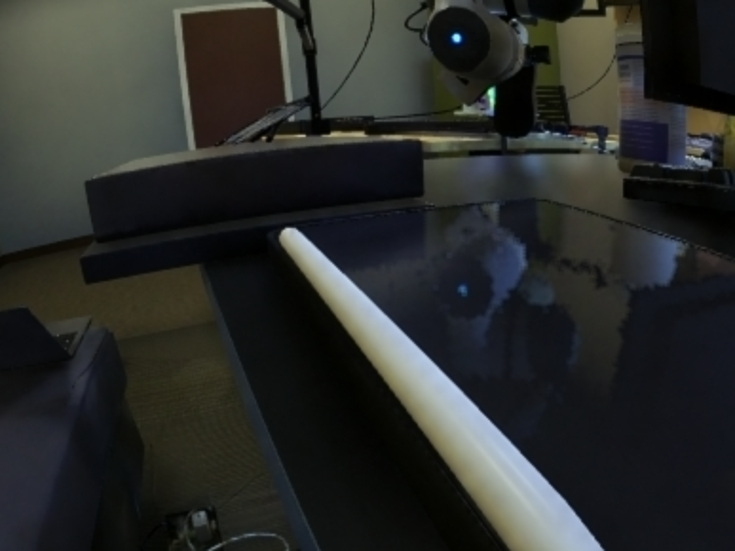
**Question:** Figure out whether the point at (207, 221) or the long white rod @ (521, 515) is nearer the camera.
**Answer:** the long white rod @ (521, 515)

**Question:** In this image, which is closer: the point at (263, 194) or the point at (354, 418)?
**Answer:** the point at (354, 418)

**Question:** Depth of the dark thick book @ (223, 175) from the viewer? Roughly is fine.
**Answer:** 9 inches

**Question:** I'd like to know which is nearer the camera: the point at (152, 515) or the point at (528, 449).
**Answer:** the point at (528, 449)

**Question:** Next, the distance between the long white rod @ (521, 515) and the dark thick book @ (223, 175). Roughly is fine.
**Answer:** 8 inches

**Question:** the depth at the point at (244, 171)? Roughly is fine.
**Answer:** 9 inches

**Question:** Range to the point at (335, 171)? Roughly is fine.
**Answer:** 9 inches

